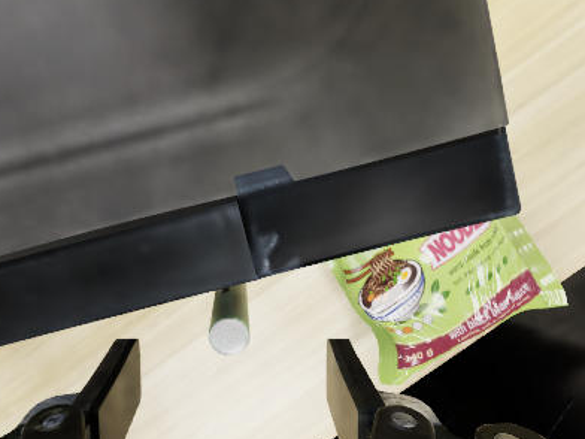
- Looking at this photo, what's the depth of point x=93, y=55? Answer in a sentence.
- Point x=93, y=55 lies at roughly 10.2 cm from the camera.
- Tell me the distance between the camera and point x=564, y=423. Answer in a sentence.
- Point x=564, y=423 appears at a camera distance of 125.2 cm.
- Checking: how far is point x=578, y=251 from my camera right now? Answer in a sentence.
- Relative to the camera, point x=578, y=251 sits at a depth of 42.6 cm.
- In this picture, how far from the camera is point x=81, y=293? Answer in a sentence.
- Measured from the camera, point x=81, y=293 is 11.4 cm away.
- Is point x=32, y=300 more than 26 cm from where the picture was taken? Yes or no?
- No
- Find the depth of point x=205, y=112. Answer in a sentence.
- In this image, the depth of point x=205, y=112 is roughly 11.0 cm.
- Quick one: depth of point x=69, y=342? Answer in a sentence.
- The range from the camera to point x=69, y=342 is 37.1 cm.
